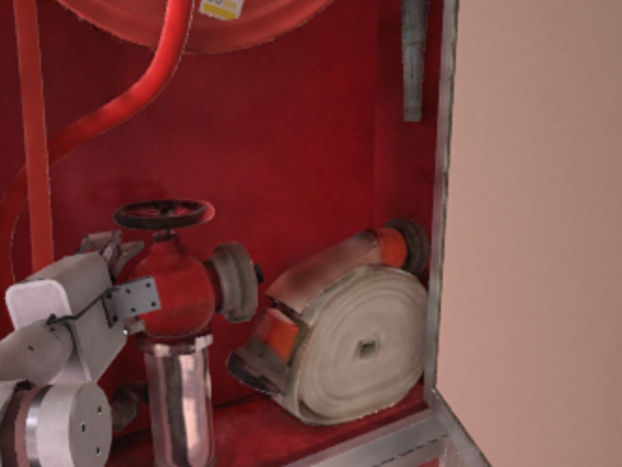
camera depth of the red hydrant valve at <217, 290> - 76.6 cm
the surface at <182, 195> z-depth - 87.4 cm
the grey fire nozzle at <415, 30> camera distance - 86.4 cm
